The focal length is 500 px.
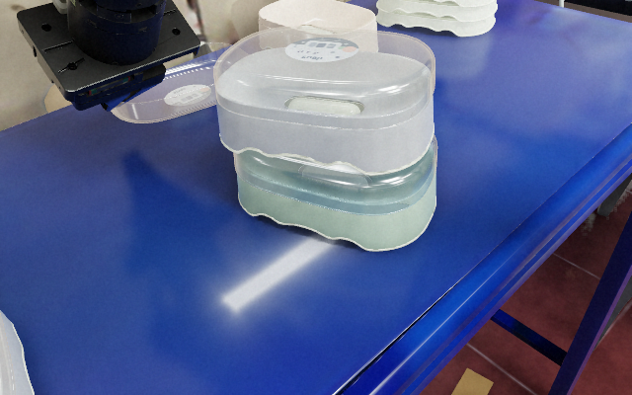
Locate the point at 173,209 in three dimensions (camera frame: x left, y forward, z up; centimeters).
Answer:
(10.0, 35.2, -0.9)

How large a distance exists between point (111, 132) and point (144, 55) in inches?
4.94

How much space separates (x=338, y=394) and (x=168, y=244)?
0.473 feet

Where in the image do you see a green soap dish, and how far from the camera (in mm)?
[293,211], 315 mm

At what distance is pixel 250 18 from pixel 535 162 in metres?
0.368

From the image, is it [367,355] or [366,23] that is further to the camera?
[366,23]

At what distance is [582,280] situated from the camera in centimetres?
127.2

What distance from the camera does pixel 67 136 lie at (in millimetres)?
437

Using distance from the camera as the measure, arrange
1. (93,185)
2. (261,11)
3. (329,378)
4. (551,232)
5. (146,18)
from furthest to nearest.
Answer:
(261,11) → (93,185) → (551,232) → (146,18) → (329,378)

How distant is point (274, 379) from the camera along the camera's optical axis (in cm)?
24.6

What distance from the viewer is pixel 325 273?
0.299m

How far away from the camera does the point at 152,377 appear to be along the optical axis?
0.251m

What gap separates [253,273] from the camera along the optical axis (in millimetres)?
302

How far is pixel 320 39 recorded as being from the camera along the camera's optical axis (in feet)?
1.019

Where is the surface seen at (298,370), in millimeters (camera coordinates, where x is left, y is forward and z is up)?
(9, 249, -86)

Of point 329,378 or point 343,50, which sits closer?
point 329,378

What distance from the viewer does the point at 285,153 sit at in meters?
0.293

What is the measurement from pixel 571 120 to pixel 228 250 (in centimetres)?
29.7
